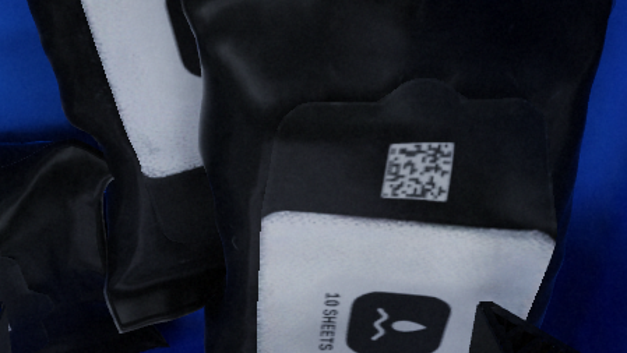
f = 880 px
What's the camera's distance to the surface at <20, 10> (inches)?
7.9
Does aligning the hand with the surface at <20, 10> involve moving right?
No
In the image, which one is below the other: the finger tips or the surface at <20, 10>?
The finger tips
